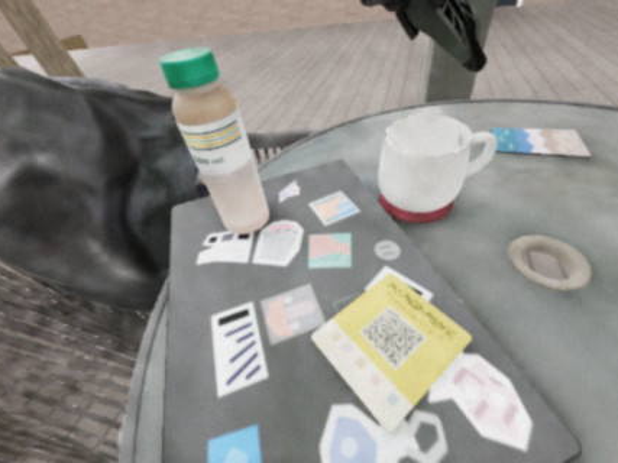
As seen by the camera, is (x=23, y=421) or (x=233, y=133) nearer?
(x=233, y=133)

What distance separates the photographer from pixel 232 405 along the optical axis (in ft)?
0.638

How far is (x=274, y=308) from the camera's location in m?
0.243

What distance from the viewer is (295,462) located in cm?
16.8

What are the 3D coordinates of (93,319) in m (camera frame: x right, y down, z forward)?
(-0.401, 0.164, 0.529)

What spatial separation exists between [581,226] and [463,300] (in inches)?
6.69

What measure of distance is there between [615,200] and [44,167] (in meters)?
0.683

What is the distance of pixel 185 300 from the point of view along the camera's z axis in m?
0.261

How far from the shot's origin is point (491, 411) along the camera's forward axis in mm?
173

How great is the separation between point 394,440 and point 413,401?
0.085ft

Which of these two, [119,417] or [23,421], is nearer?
[23,421]

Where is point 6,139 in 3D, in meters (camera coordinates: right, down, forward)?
(-0.356, -0.108, 0.337)

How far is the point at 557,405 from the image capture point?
0.190 metres

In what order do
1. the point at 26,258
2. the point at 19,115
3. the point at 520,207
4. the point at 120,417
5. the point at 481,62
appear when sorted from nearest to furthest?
the point at 481,62
the point at 520,207
the point at 19,115
the point at 26,258
the point at 120,417

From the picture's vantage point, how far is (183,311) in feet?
0.829

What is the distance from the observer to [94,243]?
1.275ft

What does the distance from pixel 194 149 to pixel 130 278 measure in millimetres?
281

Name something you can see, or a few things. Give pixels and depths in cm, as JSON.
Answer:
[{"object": "yellow sticker", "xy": [392, 333], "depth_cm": 21.3}, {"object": "chair", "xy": [93, 323], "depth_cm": 52.4}, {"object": "colorful card", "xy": [572, 146], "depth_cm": 38.4}, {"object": "white mug", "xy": [439, 165], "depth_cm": 26.8}]
